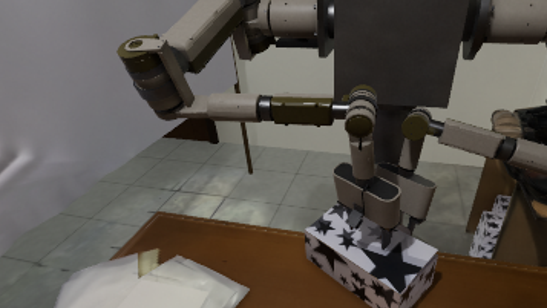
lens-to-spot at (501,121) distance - 1303 mm
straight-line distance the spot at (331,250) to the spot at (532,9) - 647 mm
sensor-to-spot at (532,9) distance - 628 mm
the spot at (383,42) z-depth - 722 mm
